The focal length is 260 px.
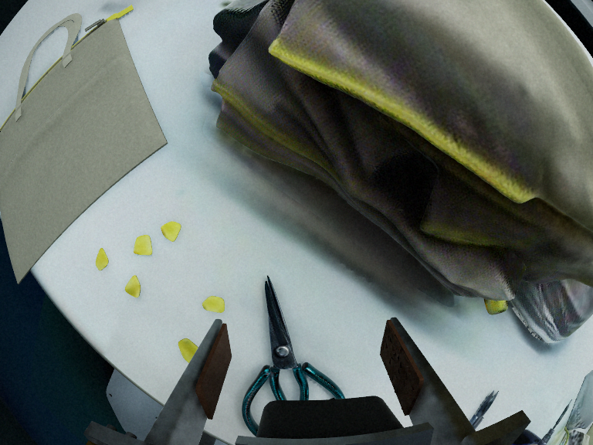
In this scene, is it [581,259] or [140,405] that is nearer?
[581,259]

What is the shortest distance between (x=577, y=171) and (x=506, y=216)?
5.4 centimetres

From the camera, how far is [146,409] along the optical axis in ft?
1.833

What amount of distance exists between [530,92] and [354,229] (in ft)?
0.554

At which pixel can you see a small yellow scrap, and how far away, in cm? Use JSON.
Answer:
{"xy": [213, 303], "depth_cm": 20.3}

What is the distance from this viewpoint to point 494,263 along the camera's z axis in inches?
5.32

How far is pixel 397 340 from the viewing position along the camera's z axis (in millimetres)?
109

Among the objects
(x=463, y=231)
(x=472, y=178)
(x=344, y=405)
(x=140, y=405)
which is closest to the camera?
(x=344, y=405)

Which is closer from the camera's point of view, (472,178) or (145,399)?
(472,178)

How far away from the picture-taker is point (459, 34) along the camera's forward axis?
6.0cm

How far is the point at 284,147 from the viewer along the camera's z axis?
183 mm

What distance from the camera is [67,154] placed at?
0.200 metres

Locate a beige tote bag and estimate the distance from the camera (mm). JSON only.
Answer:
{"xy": [99, 99], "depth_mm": 206}

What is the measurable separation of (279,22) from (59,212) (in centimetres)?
28.4

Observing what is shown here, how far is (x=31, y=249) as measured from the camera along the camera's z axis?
19.3cm

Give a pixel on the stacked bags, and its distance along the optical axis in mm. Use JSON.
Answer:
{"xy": [383, 81], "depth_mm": 87}

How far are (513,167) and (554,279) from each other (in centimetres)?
19.2

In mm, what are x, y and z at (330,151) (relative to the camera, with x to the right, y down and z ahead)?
(21, -43, 149)

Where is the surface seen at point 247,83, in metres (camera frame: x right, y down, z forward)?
(-0.035, -0.100, 0.165)

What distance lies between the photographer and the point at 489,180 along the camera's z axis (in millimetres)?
83

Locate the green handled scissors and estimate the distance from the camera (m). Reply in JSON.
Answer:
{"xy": [283, 358], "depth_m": 0.196}
